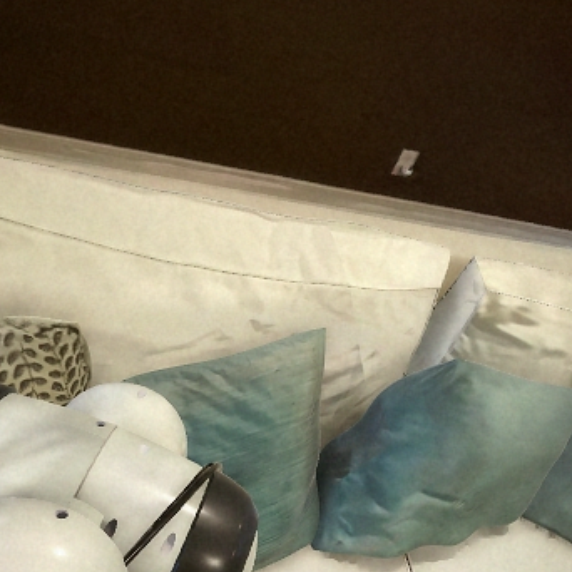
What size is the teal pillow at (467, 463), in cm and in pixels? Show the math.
Real size ≈ 43.5 cm
Edges: (324, 448), (548, 472)
Size in the image = sqrt((548 - 324)^2 + (472 - 448)^2) = 225 px
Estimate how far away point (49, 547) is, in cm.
31.6
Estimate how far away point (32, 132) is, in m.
2.262
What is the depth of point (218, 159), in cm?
253.8
